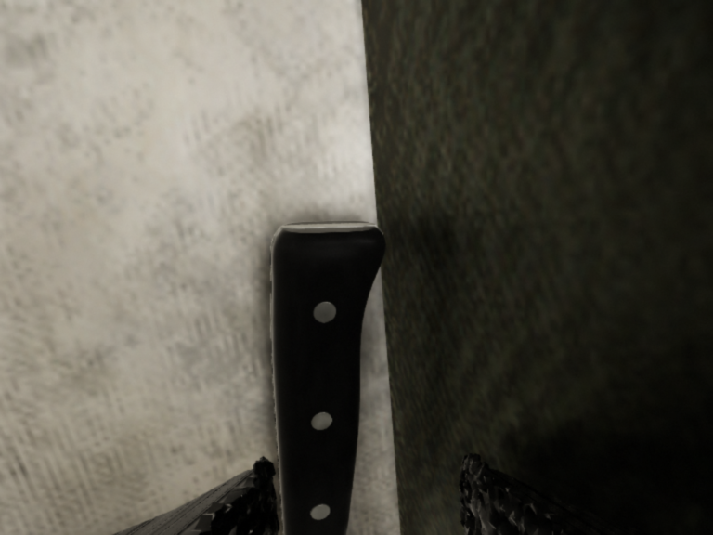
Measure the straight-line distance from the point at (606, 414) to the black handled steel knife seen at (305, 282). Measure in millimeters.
65 mm or so.
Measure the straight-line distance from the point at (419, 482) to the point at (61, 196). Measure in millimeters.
126 mm or so.
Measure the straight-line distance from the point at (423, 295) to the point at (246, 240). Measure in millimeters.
48 mm or so.
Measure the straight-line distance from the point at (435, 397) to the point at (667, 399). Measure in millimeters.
62 mm or so.
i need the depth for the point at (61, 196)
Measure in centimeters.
I'd estimate 10.3 cm.
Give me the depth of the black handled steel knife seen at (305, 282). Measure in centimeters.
10.3 cm from the camera.
